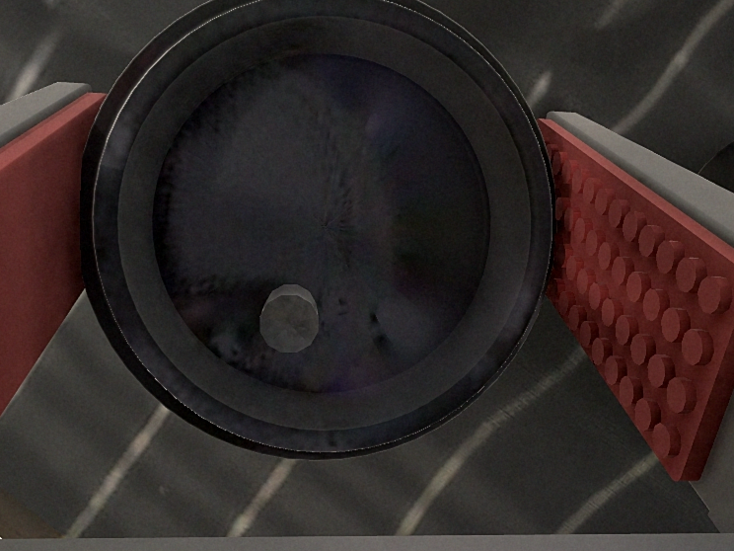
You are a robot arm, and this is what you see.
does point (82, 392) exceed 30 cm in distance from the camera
no
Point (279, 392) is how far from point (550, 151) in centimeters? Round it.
5
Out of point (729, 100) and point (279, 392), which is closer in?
point (279, 392)
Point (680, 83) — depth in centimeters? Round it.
21
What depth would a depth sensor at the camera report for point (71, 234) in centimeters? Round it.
8
